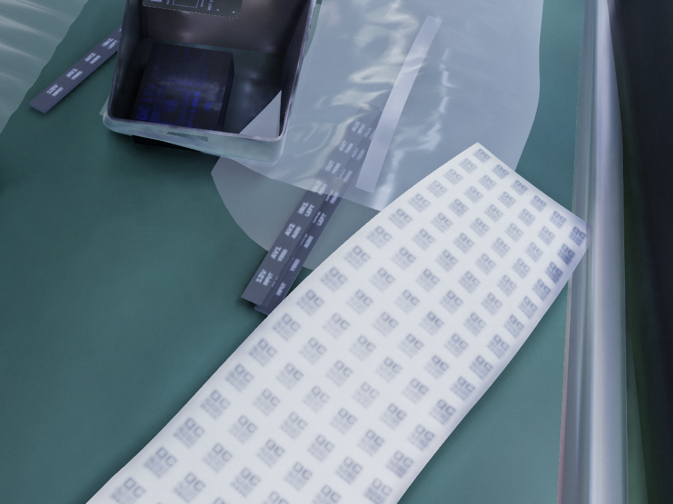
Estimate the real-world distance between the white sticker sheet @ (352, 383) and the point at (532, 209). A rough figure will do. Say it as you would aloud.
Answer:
sixteen centimetres
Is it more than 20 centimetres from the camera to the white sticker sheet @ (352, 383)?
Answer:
yes
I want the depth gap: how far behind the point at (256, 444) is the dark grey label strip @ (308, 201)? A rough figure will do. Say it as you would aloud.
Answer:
eight centimetres
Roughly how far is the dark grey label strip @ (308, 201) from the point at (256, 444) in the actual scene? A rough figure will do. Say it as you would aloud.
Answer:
fifteen centimetres
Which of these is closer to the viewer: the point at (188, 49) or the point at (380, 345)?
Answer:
the point at (380, 345)
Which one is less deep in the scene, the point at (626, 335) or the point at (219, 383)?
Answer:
the point at (219, 383)
